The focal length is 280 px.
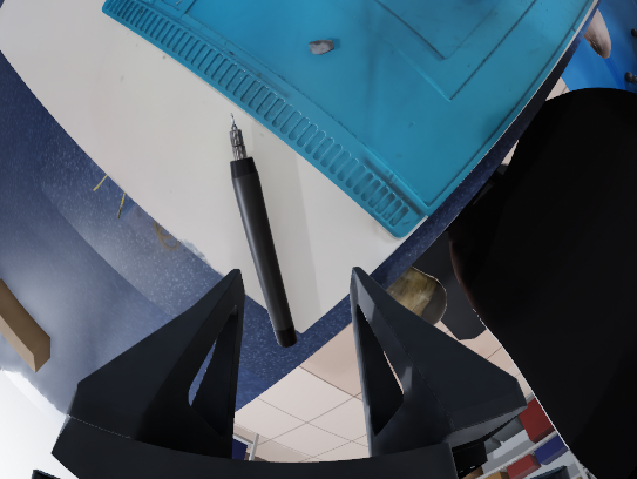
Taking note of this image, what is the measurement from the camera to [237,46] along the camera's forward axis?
143 millimetres

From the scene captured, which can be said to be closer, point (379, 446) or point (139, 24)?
point (379, 446)

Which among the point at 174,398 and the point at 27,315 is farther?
the point at 27,315

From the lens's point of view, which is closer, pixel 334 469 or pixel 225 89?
pixel 334 469

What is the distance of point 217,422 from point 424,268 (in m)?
0.987

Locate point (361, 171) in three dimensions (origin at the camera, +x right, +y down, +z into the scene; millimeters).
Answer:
(28, -43, 173)

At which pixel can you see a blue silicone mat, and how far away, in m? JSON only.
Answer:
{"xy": [459, 47], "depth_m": 0.138}

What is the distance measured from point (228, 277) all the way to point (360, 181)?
112 mm

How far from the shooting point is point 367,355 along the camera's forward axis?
92mm

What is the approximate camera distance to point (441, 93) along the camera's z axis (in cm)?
15.0

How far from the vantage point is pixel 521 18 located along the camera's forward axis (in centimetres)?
12.0

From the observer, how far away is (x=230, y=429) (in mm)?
79

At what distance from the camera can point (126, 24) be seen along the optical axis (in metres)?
0.129

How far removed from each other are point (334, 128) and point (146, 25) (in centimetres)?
16.3

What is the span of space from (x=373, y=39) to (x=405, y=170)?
8.7 centimetres

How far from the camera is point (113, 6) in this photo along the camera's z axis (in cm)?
12.2

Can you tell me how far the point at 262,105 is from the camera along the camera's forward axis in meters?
0.159

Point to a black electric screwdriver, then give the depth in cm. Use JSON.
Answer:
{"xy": [243, 174], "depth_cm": 16.1}

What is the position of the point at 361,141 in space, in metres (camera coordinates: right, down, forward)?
(0.027, -0.060, 0.165)
